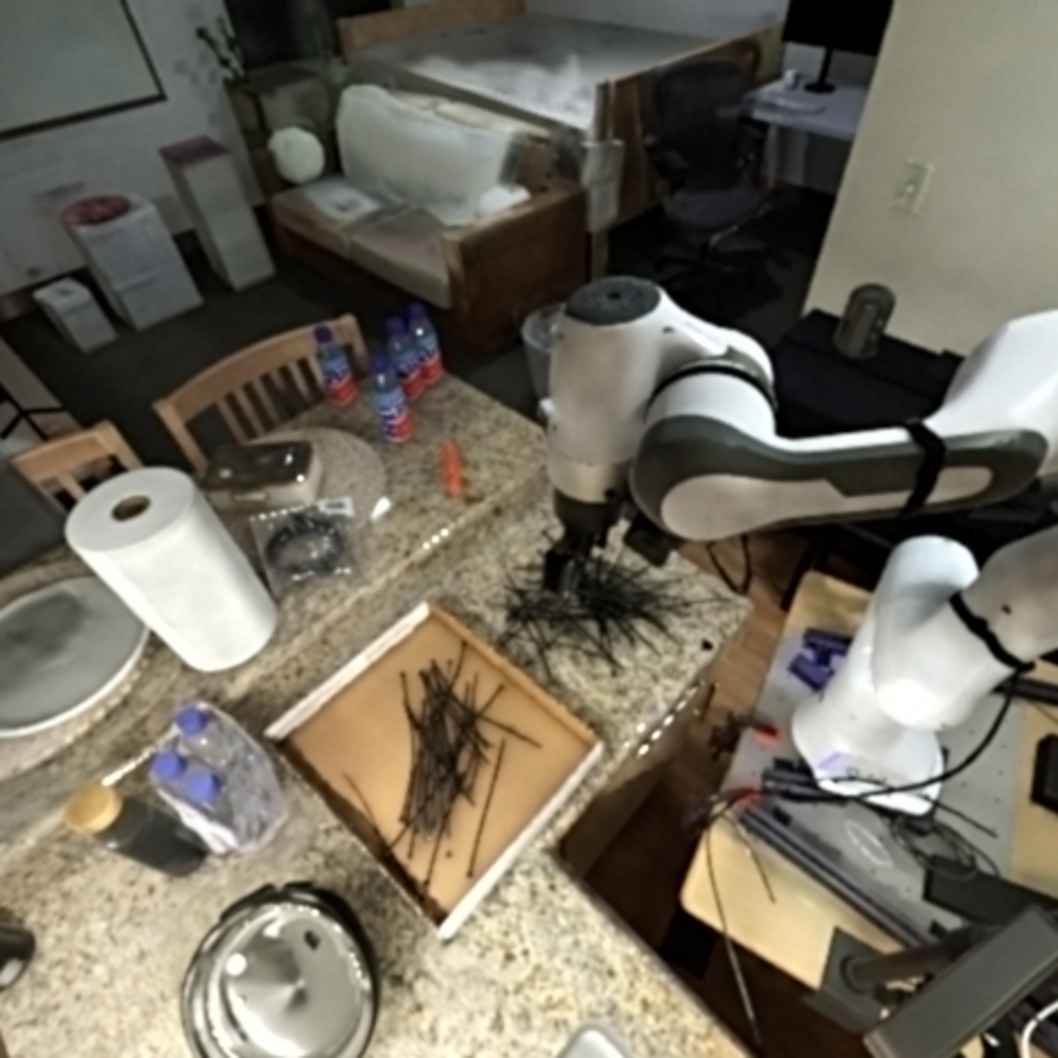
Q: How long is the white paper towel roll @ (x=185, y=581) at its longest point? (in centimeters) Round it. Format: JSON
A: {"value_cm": 31}
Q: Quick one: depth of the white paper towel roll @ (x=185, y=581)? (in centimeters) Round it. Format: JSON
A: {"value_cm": 78}
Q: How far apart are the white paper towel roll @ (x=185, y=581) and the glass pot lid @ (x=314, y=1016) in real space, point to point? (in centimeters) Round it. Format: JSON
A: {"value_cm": 54}
